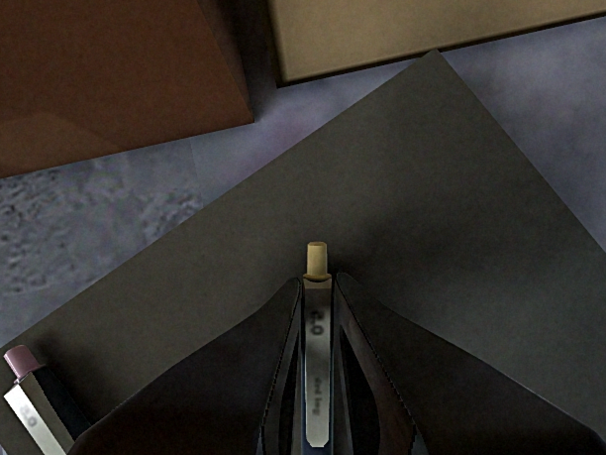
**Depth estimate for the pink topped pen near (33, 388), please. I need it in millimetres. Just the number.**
102

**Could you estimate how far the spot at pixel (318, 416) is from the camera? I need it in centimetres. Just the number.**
8.9

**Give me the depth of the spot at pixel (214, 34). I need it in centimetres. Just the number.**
9.6

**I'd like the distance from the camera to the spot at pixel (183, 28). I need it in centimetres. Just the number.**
8.9

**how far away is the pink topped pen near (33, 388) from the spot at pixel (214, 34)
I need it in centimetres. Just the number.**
13.1

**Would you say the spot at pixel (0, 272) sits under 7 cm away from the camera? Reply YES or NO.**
NO.

